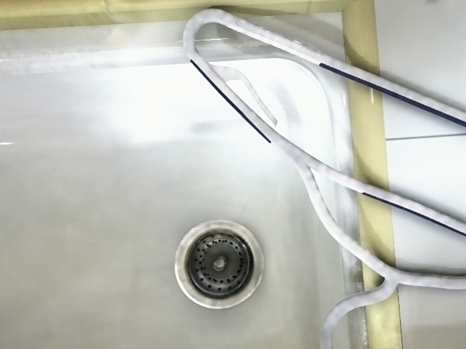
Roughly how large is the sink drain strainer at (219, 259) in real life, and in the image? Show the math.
Physical size ≈ 8.0 cm
Endpoints: (219, 232), (219, 294)
Size in pixels = 294 − 232 = 62 px
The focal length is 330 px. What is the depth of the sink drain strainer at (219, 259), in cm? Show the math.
Distance = focal length × physical size ÷ size in pixels = 330 × 8.0 ÷ 62 = 42.6 cm
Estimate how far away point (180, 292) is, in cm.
42.6
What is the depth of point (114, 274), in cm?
41.9
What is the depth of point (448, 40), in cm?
26.0
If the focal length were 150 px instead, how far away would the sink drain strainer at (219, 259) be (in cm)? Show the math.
Distance = focal length × physical size ÷ size in pixels = 150 × 8.0 ÷ 62 = 19.4 cm
